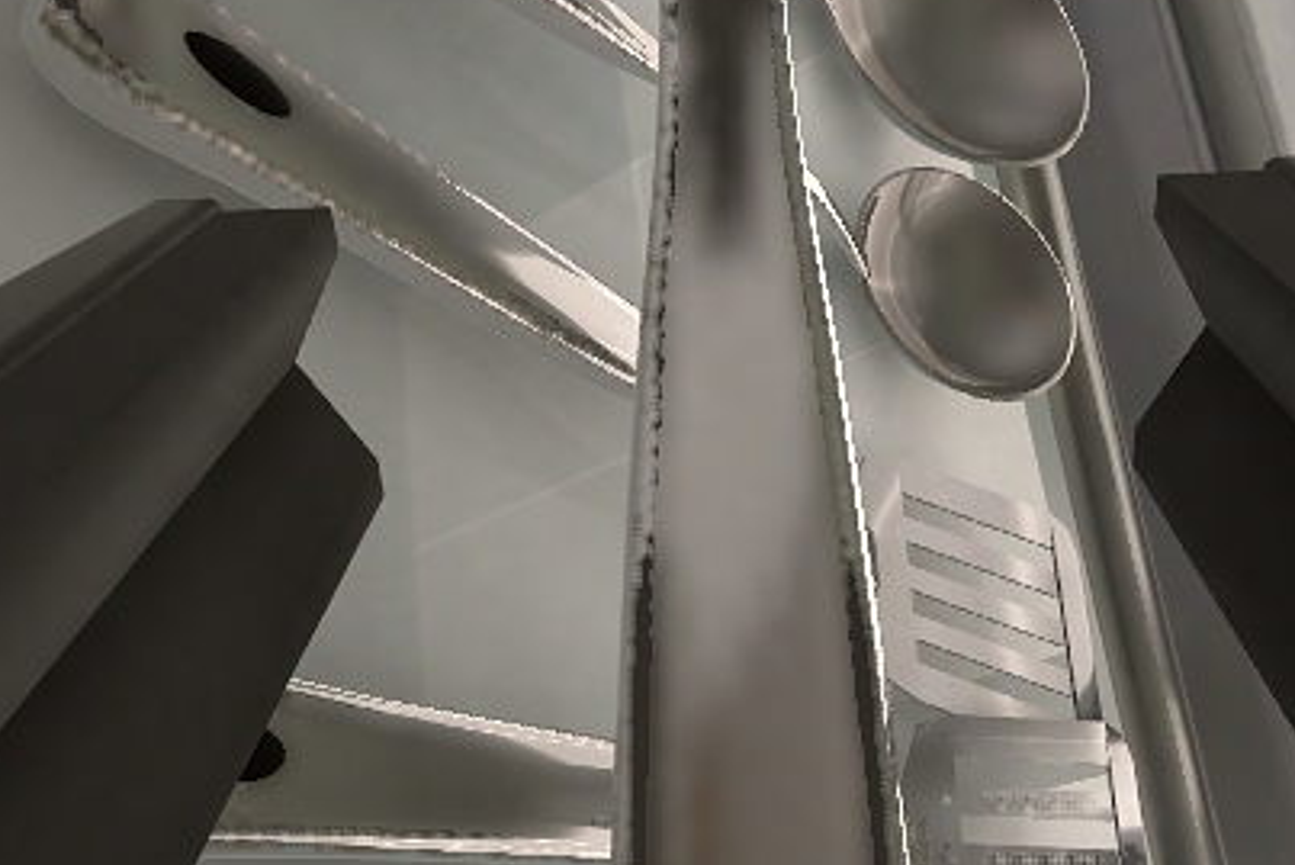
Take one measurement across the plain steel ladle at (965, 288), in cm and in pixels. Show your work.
Physical size: about 7.8 cm
Edges: (901, 170), (1024, 398)
Apparent size = sqrt((1024 - 901)^2 + (398 - 170)^2) = 259 px
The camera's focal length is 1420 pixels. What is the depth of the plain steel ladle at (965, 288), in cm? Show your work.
Distance = focal length * physical size / apparent size = 1420 * 7.8 / 259 = 42.8 cm
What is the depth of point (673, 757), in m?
0.10
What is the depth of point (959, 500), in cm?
39.4
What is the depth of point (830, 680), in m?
0.10
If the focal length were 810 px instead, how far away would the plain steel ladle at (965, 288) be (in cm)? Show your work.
Distance = focal length * physical size / apparent size = 810 * 7.8 / 259 = 24.4 cm
